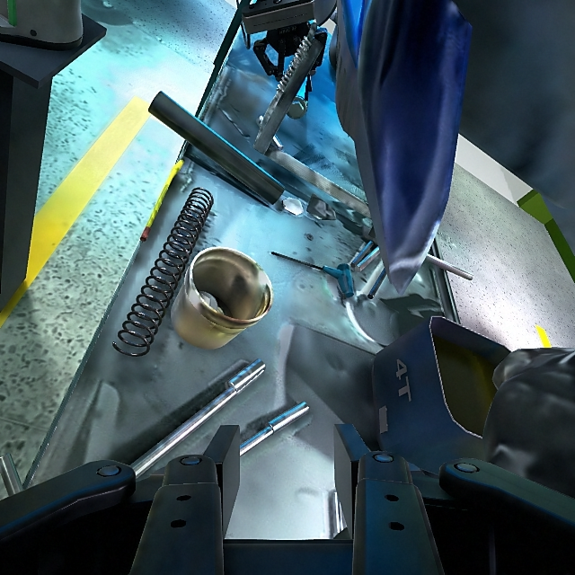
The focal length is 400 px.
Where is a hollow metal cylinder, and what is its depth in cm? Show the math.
Pixel: (212, 329)
Edge pixels: (180, 335), (255, 261)
Size in the image = √((255 - 180)² + (335 - 261)²) = 105 px
Actual size ≈ 11.5 cm
Depth = focal length · actual size / size in the image = 400 · 11.5 / 105 = 43.8 cm
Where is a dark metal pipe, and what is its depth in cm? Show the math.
Pixel: (218, 154)
Edge pixels: (153, 99), (281, 196)
Size in the image = √((281 - 153)² + (196 - 99)²) = 161 px
Actual size ≈ 22.8 cm
Depth = focal length · actual size / size in the image = 400 · 22.8 / 161 = 56.6 cm
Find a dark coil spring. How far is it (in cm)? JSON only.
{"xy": [150, 331], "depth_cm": 38.9}
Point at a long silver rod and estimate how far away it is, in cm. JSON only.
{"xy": [222, 399], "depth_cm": 40.8}
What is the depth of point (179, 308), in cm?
42.0
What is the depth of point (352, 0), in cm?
33.5
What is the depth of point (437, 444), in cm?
43.8
